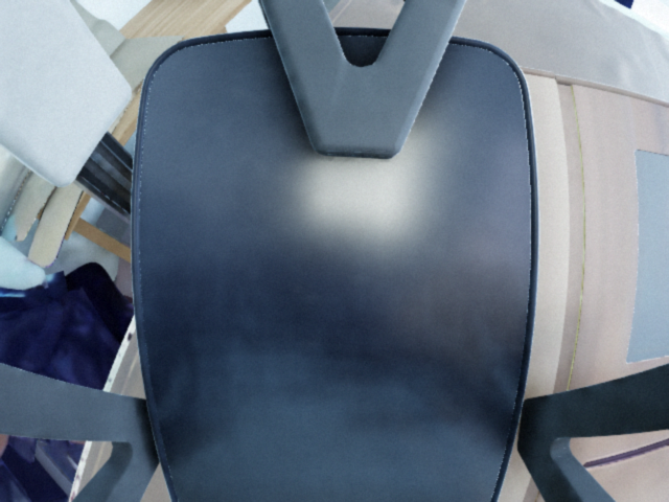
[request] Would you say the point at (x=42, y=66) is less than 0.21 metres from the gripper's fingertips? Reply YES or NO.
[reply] NO.
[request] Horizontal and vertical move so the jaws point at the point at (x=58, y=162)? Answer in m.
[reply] 0.331 metres left and 0.172 metres up in the gripper frame.
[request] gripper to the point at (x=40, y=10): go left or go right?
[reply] Left.
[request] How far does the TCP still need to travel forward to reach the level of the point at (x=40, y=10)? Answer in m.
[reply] Still 0.097 metres.
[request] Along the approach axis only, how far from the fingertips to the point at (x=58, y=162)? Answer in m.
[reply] The point at (x=58, y=162) is 0.222 metres ahead.
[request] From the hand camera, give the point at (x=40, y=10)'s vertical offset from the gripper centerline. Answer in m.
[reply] Target offset 0.301 metres up.
